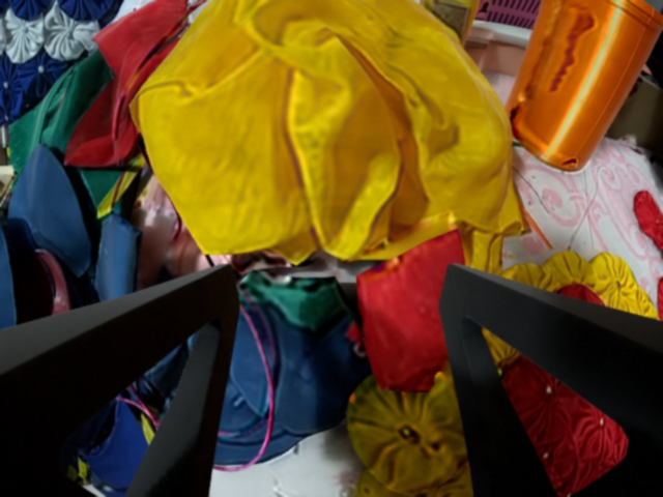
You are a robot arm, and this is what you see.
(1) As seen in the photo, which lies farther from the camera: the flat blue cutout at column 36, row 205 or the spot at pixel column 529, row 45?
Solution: the spot at pixel column 529, row 45
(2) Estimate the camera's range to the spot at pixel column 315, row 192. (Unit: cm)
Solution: approximately 9.0 cm
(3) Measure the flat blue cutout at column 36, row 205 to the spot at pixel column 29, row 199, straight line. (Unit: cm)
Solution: approximately 1.7 cm
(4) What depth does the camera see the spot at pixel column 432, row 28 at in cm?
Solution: approximately 9.5 cm
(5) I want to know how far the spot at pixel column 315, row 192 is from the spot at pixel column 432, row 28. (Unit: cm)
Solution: approximately 8.9 cm
